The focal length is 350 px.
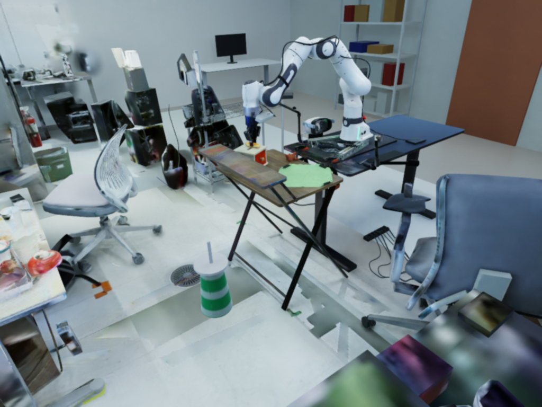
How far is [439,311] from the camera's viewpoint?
1783 millimetres

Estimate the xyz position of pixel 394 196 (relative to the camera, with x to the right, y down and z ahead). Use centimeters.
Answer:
(52.9, -2.8, 150.3)

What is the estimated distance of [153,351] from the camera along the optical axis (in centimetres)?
178.4

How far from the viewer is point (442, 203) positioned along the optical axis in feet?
3.52

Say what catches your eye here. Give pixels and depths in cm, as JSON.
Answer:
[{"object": "pale office chair", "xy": [86, 201], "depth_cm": 220.7}, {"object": "green cloth", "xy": [319, 178], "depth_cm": 188.7}, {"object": "headset", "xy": [314, 124], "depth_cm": 225.9}]

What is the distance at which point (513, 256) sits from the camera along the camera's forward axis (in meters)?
1.12

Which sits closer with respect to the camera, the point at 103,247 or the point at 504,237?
the point at 504,237

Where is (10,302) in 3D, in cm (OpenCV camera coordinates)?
(-93.9, 35.6, 126.0)

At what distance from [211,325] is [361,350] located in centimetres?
80.5

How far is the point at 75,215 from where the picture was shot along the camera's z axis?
2192 mm

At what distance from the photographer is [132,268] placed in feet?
7.77

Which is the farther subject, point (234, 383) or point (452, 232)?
point (234, 383)

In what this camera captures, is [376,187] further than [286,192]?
Yes

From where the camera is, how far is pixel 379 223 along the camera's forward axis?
2821 mm

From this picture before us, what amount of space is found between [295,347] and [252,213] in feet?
4.62

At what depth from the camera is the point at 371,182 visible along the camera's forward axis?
350.9 centimetres

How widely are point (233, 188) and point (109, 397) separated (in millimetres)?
2150

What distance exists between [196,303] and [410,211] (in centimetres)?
133.8
